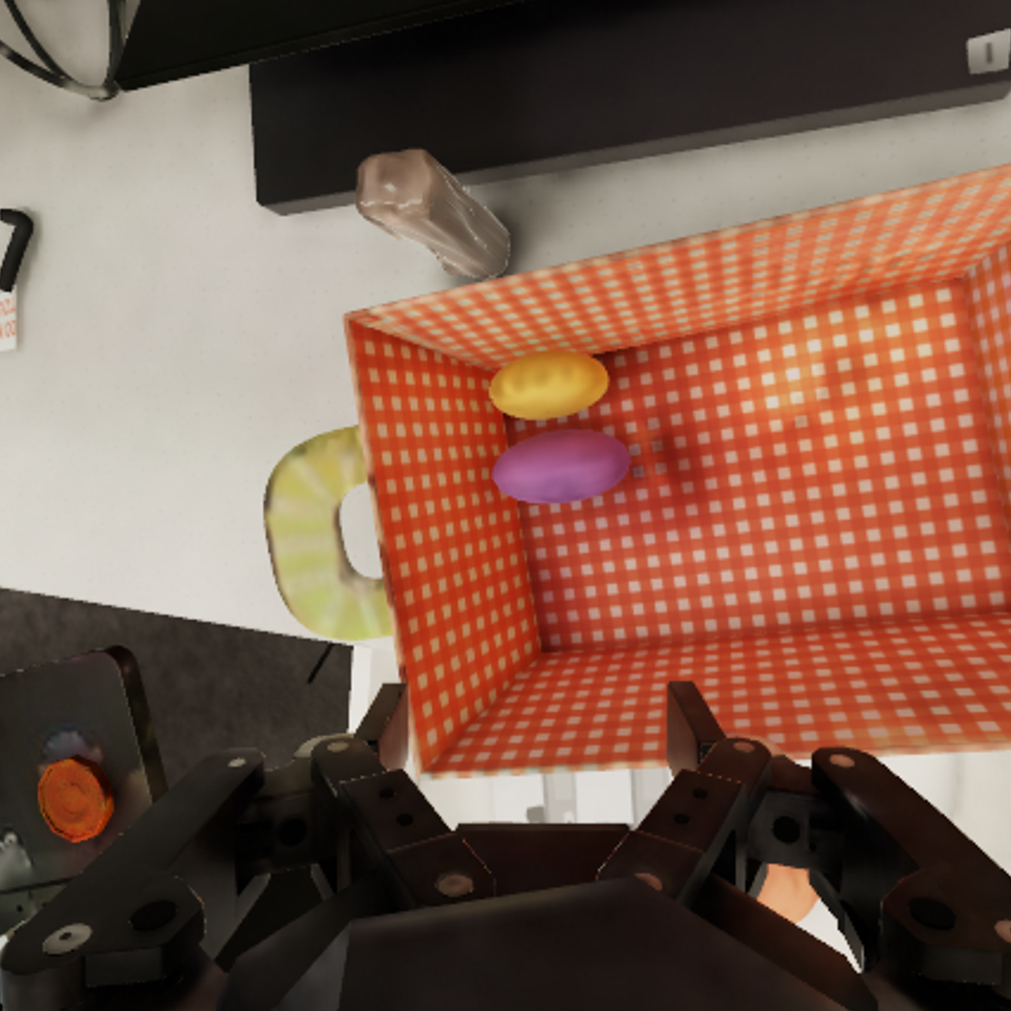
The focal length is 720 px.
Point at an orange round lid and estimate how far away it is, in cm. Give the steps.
Location: (67, 789)
Opposite edges: (57, 762), (94, 835)
Apparent size = sqrt((94 - 57)^2 + (835 - 762)^2) = 82 px
Real size: about 6.2 cm
Distance = focal length * real size / apparent size = 720 * 6.2 / 82 = 54.4 cm
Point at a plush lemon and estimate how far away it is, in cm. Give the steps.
Location: (532, 395)
Opposite edges: (491, 385), (607, 385)
Apparent size = 607 - 491 = 116 px
Real size: about 5.1 cm
Distance = focal length * real size / apparent size = 720 * 5.1 / 116 = 31.7 cm
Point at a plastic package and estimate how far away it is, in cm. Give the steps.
Location: (468, 245)
Opposite edges: (416, 241), (457, 180)
Apparent size = sqrt((457 - 416)^2 + (241 - 180)^2) = 73 px
Real size: about 3.0 cm
Distance = focal length * real size / apparent size = 720 * 3.0 / 73 = 29.6 cm
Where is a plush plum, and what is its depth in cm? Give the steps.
Location: (577, 478)
Opposite edges: (494, 466), (628, 466)
Apparent size = 628 - 494 = 134 px
Real size: about 5.8 cm
Distance = focal length * real size / apparent size = 720 * 5.8 / 134 = 31.2 cm
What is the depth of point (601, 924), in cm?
6.4
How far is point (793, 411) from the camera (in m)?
0.323
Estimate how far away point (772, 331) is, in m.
0.325
